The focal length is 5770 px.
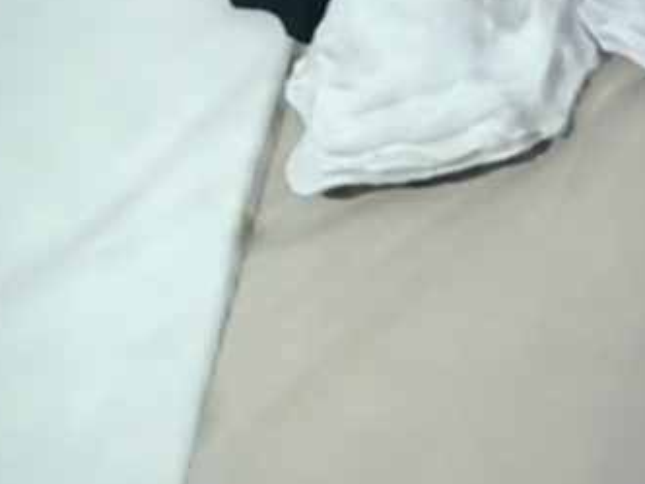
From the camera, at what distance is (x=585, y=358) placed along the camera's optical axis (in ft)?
13.22

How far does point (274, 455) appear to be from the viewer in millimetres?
4105

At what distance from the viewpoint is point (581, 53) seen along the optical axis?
13.605ft

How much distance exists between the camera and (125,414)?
13.742 ft

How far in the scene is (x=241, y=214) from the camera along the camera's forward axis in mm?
4230

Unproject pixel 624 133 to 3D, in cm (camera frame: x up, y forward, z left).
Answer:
(7.7, 410.3, -21.5)

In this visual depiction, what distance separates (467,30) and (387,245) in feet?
0.54

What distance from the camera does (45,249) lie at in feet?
14.16

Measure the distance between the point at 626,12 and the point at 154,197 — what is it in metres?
0.40

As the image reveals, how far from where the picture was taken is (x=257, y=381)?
4.15 m

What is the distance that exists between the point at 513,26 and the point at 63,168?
0.40 metres

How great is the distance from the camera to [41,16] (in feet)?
14.60

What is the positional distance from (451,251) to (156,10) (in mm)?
387

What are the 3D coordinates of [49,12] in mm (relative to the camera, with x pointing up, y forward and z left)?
(177, 4449, 211)

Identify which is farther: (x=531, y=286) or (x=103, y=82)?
(x=103, y=82)
